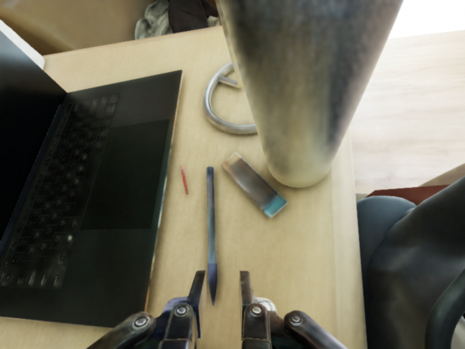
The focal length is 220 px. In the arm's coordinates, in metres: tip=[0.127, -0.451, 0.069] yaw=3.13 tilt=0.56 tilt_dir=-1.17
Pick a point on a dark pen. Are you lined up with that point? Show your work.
Dark pen: at (211, 196)
Where the gripper would land: (242, 278)
Error right in the image ≈ -0.033 m
Error up in the image ≈ 0.085 m
Image right, in the arm's axes = (cos(yaw), sin(yaw)) = (cos(3.13), sin(3.13)) = (-1.000, 0.012)
Image up, in the arm's axes = (-sin(yaw), cos(yaw)) = (-0.012, -1.000)
Move = error right × image right + error up × image up = -0.033 × (-1.000, 0.012) + 0.085 × (-0.012, -1.000) = (0.032, -0.085) m
Target = tip + move = (0.127, -0.451) + (0.032, -0.085) = (0.159, -0.536) m
Distance to move = √(0.032² + (-0.085)²) = 0.091 m
Lined up (within 0.02 m)? 0.091 ≥ 0.02, so no
